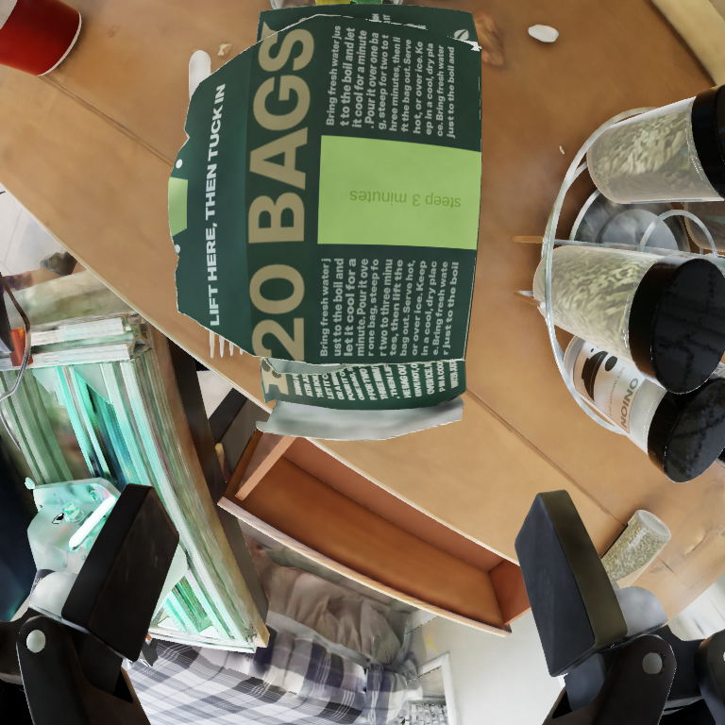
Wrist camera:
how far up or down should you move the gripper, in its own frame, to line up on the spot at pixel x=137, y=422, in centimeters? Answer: Down 12.1 cm.
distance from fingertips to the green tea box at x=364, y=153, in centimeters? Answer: 8.5 cm.
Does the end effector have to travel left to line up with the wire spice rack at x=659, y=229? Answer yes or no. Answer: No.
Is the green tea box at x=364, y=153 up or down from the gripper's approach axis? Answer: Up.
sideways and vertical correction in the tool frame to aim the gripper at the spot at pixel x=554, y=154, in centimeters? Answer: Right 10.8 cm; up 8.8 cm.
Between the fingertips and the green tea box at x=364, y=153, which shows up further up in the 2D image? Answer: The green tea box at x=364, y=153.
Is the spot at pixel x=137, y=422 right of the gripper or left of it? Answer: Left.
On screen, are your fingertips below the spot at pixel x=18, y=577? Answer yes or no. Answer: No.
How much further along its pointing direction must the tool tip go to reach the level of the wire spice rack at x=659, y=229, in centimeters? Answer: 12.0 cm.
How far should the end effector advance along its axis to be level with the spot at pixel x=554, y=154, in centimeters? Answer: 13.4 cm.
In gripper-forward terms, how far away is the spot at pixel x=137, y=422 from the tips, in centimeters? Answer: 16.6 cm.
